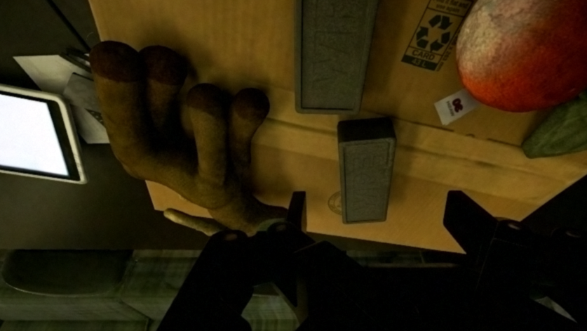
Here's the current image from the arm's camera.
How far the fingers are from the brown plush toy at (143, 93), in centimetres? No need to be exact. 18
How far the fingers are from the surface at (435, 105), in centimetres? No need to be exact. 8
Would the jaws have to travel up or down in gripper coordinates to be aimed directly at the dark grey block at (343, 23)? up
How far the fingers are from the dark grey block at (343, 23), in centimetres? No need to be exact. 11
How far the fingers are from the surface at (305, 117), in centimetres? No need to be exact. 12
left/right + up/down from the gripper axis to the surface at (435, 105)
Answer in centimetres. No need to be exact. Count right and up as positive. [5, 5]
